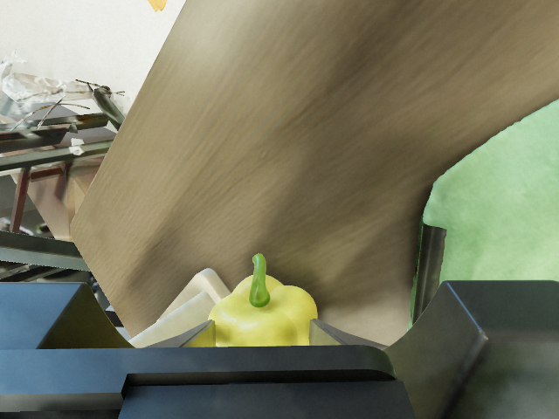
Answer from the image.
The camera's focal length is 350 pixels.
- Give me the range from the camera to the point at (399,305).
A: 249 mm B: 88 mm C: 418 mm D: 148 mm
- D
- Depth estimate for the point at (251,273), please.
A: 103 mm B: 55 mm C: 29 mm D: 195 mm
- D
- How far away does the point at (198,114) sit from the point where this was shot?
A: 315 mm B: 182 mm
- B
